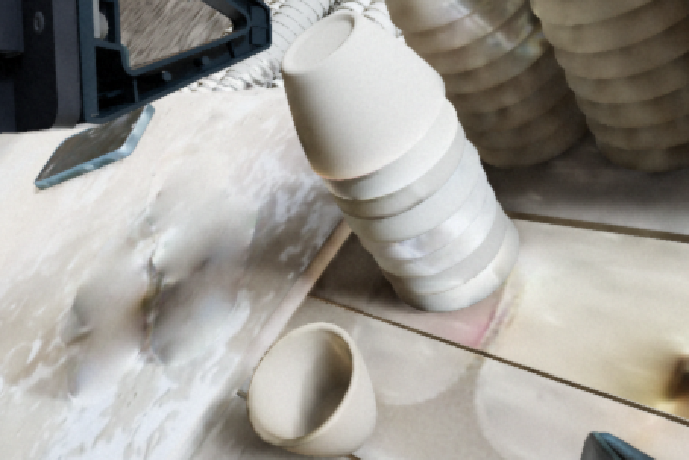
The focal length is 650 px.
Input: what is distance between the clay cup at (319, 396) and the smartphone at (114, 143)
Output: around 43.7 cm
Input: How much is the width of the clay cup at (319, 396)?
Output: around 5.9 cm
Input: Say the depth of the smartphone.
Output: around 68.6 cm
